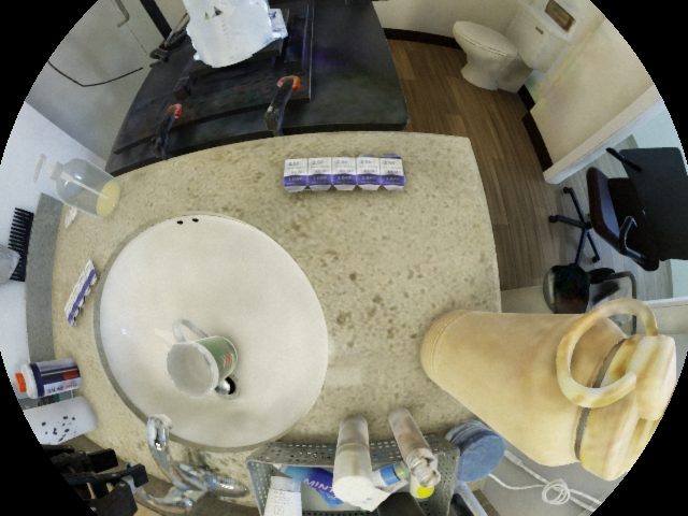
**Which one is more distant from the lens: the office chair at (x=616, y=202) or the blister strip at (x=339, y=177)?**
Of the pair the office chair at (x=616, y=202) and the blister strip at (x=339, y=177), the one farther out is the office chair.

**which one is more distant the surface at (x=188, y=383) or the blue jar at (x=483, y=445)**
Checking the surface at (x=188, y=383) against the blue jar at (x=483, y=445), the farther from the camera turns out to be the surface at (x=188, y=383).

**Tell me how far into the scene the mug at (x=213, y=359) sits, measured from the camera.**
The mug at (x=213, y=359) has a depth from the camera of 0.304 metres.

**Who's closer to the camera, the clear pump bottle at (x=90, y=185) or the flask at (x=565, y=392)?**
Comparing the clear pump bottle at (x=90, y=185) with the flask at (x=565, y=392), the nearer to the camera is the flask.

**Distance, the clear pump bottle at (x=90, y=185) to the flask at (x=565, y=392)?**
Taking depth into account, the clear pump bottle at (x=90, y=185) and the flask at (x=565, y=392) are 0.531 metres apart.

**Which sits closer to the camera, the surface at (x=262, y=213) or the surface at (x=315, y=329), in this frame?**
In the depth comparison of the surface at (x=262, y=213) and the surface at (x=315, y=329), the closer one is the surface at (x=262, y=213).

